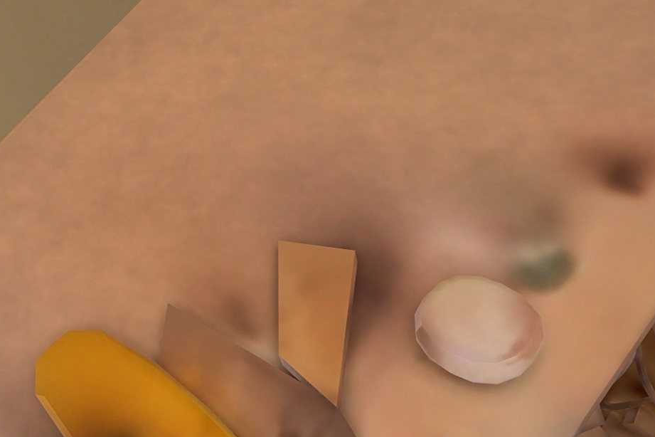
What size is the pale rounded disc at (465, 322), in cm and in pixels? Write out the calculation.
Physical size ≈ 8.4 cm
Edge pixels: (421, 301), (535, 357)
Size in the image = √((535 - 421)² + (357 - 301)²) = 127 px
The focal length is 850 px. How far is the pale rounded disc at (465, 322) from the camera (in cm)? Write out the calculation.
Distance = focal length × physical size / size in the image = 850 × 8.4 / 127 = 56.2 cm
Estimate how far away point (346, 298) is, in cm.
64.0
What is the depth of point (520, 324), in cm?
56.0
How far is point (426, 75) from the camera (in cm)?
75.7
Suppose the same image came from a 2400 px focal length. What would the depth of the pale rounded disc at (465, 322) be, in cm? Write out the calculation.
Distance = focal length × physical size / size in the image = 2400 × 8.4 / 127 = 158.7 cm
